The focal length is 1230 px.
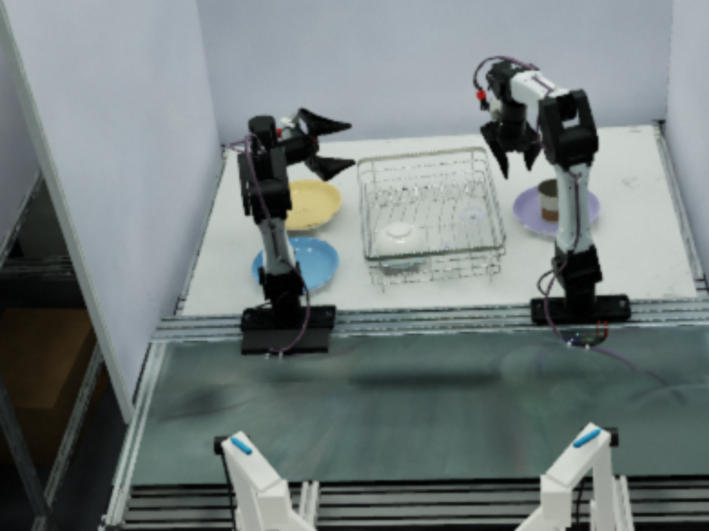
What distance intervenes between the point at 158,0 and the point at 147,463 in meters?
1.041

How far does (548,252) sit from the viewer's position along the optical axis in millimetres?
2723

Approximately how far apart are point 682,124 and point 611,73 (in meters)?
0.242

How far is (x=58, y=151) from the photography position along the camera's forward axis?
2157 mm

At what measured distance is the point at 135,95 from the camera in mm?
2584

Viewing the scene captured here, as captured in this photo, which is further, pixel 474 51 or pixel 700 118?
pixel 474 51

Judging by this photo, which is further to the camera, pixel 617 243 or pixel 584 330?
pixel 617 243

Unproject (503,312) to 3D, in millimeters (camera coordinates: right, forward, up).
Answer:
(308, 2569, -98)

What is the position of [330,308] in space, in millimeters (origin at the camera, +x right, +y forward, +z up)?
(-50, 2603, -92)

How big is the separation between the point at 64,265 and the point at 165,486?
151.1 cm

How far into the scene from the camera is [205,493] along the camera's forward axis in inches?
88.91

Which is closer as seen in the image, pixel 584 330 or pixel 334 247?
pixel 584 330

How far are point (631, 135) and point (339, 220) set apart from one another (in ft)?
2.531

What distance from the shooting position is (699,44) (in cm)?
270.9

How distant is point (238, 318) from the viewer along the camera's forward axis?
265.3cm

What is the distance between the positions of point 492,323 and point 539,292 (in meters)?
0.144

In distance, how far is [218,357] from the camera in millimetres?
2543

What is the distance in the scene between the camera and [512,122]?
260.6 cm

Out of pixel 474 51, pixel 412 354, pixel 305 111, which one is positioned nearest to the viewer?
pixel 412 354

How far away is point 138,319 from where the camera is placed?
8.388ft

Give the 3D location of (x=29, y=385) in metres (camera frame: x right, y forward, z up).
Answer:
(-0.949, 3.597, -0.350)

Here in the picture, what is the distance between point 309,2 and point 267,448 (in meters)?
1.191

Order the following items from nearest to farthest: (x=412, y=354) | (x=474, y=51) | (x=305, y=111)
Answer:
1. (x=412, y=354)
2. (x=305, y=111)
3. (x=474, y=51)
